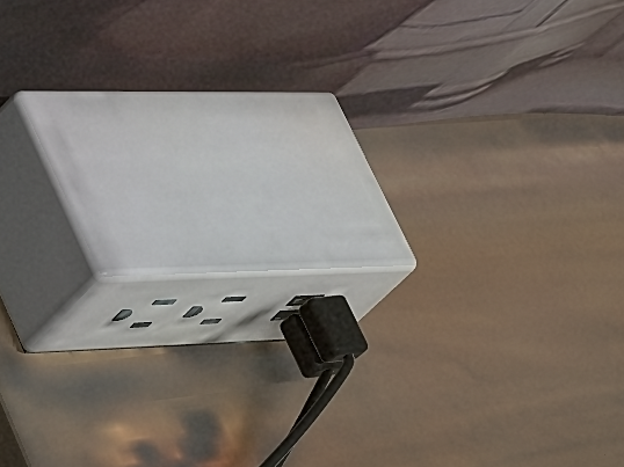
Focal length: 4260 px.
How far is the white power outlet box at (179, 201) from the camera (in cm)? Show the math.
Physical size ≈ 8.1 cm
Opposite edges: (174, 91), (187, 346)
Size in pixels = √((187 - 174)² + (346 - 91)²) = 255 px
Distance = focal length × physical size / size in pixels = 4260 × 8.1 / 255 = 135.3 cm
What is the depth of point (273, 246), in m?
1.345
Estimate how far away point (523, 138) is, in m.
1.544
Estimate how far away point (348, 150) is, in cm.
139.9
